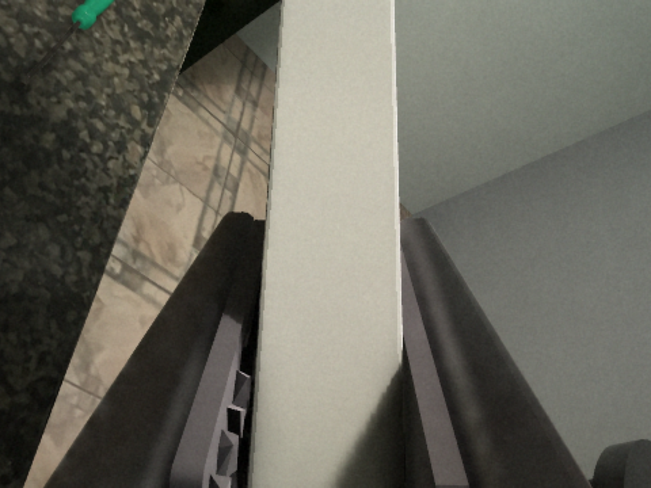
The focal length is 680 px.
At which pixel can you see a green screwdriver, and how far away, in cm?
(84, 21), 57.6 cm

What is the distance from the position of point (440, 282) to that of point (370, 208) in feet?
0.036

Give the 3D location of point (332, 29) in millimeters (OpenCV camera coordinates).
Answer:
(1, -22, 71)

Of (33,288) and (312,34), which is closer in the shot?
(312,34)

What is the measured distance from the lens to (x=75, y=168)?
0.529 meters

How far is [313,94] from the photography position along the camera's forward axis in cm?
6.7

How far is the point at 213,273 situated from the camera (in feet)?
0.220

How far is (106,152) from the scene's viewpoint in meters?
0.561

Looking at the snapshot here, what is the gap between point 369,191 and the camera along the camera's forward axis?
0.205ft

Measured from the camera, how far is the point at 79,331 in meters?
0.479

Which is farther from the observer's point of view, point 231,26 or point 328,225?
point 231,26

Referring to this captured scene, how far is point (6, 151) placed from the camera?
1.590 ft

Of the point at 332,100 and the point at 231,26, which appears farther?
the point at 231,26

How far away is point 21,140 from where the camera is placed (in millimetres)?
498

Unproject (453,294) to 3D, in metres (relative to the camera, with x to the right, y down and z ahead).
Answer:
(0.012, 0.005, 0.064)

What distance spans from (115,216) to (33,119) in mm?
94
